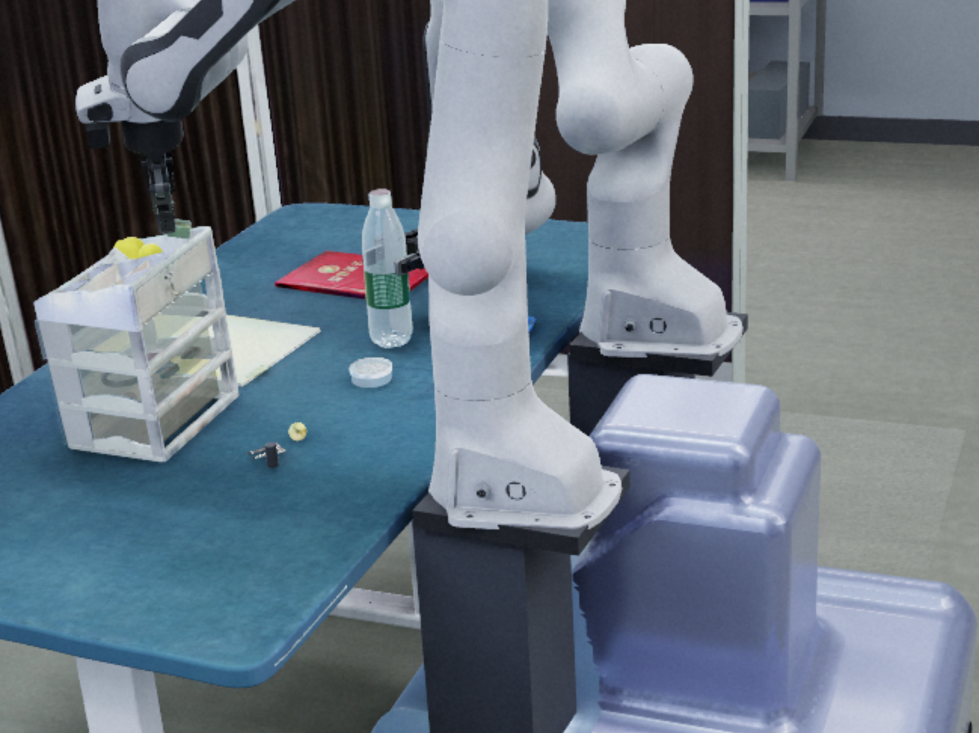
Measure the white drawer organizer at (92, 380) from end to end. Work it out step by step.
Actual span ≈ 27.0 cm
Edge pixels: (119, 261), (160, 461)
Apparent span = sqrt((160 - 119)^2 + (461 - 261)^2) = 204 px
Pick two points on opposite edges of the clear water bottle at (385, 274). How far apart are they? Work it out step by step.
Actual span ≈ 20.2 cm
Edge pixels: (380, 208), (392, 346)
Apparent span = sqrt((392 - 380)^2 + (346 - 208)^2) = 139 px
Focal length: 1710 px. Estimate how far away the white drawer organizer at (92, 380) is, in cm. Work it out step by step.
Distance from the camera = focal length * actual span / apparent span = 1710 * 27.0 / 204 = 226.3 cm
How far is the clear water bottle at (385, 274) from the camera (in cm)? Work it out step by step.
Distance from the camera = focal length * actual span / apparent span = 1710 * 20.2 / 139 = 248.5 cm
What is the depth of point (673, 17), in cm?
315.3
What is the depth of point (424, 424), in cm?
221.3
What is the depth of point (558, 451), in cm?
191.0
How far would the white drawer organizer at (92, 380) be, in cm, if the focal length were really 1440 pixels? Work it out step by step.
Distance from the camera = focal length * actual span / apparent span = 1440 * 27.0 / 204 = 190.6 cm
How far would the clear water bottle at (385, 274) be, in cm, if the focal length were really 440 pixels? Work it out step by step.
Distance from the camera = focal length * actual span / apparent span = 440 * 20.2 / 139 = 63.9 cm
